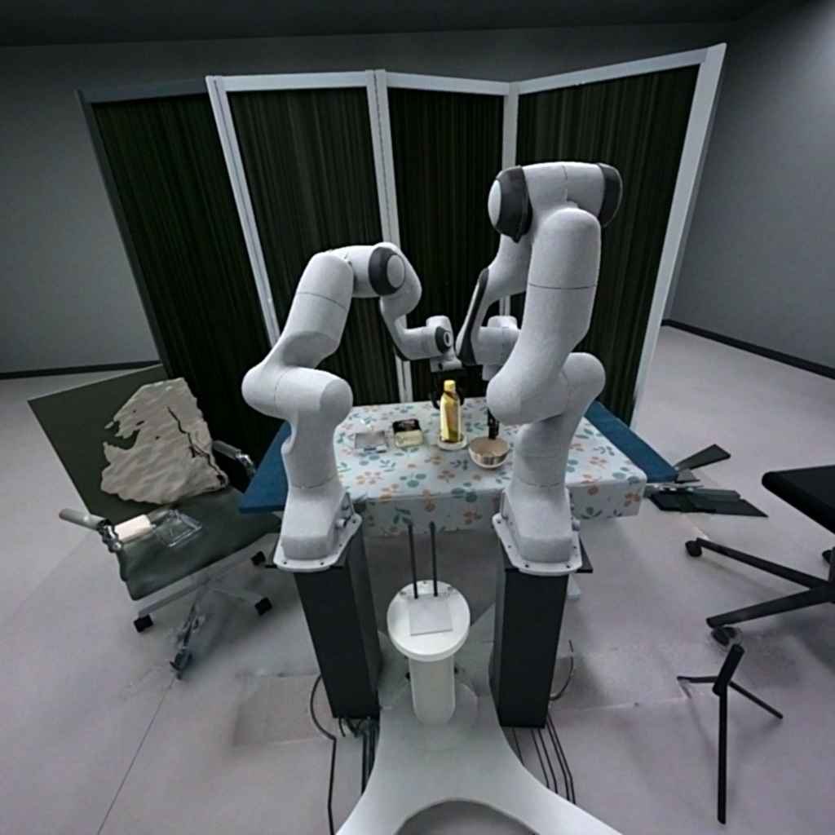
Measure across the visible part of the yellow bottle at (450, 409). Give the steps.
True size ≈ 17.2 cm
Opposite edges: (450, 390), (450, 443)
Apparent size = 443 − 390 = 53 px
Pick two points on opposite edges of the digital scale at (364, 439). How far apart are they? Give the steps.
True size ≈ 10.2 cm
Opposite edges: (353, 445), (385, 441)
Apparent size = √((385 − 353)² + (445 − 441)²) = 32 px
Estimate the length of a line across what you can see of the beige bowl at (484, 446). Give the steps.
True size ≈ 10.7 cm
Opposite edges: (469, 452), (508, 452)
Apparent size = 508 − 469 = 39 px
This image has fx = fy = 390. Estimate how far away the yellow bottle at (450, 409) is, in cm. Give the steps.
Distance from the camera = focal length × true size / apparent size = 390 × 17.2 / 53 = 126.6 cm
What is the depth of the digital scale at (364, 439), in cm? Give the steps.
Distance from the camera = focal length × true size / apparent size = 390 × 10.2 / 32 = 124.3 cm
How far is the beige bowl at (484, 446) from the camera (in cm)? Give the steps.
Distance from the camera = focal length × true size / apparent size = 390 × 10.7 / 39 = 107.0 cm
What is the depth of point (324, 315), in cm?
75.8
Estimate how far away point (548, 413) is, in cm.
69.8
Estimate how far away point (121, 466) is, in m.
1.42
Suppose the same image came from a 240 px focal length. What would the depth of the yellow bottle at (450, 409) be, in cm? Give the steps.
Distance from the camera = focal length × true size / apparent size = 240 × 17.2 / 53 = 77.9 cm
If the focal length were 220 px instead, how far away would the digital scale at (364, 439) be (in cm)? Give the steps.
Distance from the camera = focal length × true size / apparent size = 220 × 10.2 / 32 = 70.1 cm
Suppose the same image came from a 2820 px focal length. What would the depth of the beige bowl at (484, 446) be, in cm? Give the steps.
Distance from the camera = focal length × true size / apparent size = 2820 × 10.7 / 39 = 773.7 cm
